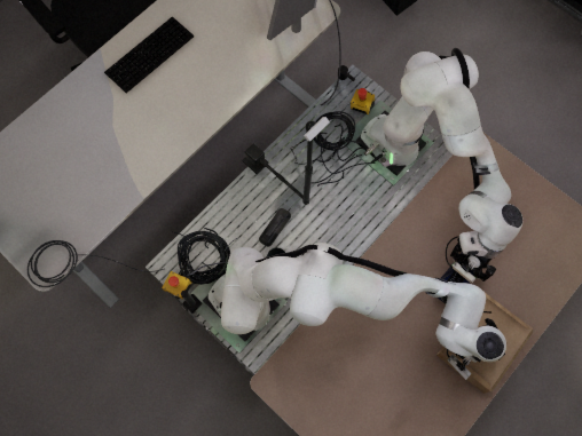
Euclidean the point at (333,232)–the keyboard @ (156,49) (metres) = 1.02
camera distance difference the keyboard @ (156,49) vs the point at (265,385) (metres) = 0.49
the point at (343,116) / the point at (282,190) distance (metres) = 0.38
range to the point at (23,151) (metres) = 2.56
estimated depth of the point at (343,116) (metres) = 2.58
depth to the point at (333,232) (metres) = 2.47
